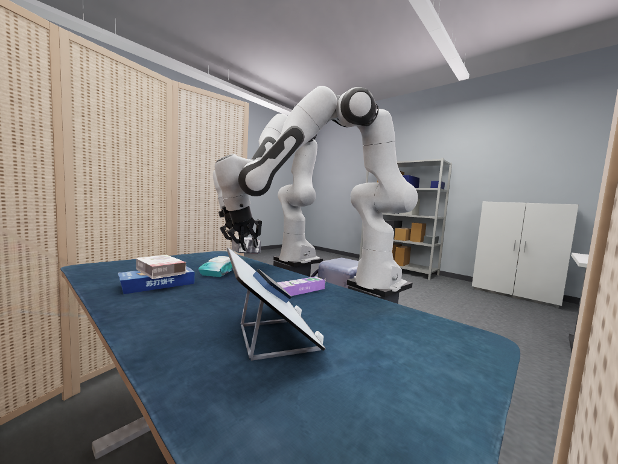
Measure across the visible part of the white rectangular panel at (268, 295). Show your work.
Actual size ≈ 25.2 cm
Opposite edges: (230, 261), (325, 347)
Size in pixels = √((325 - 230)² + (347 - 261)²) = 128 px
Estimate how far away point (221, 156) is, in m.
1.833
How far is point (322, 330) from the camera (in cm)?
64.6
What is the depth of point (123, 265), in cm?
111.3
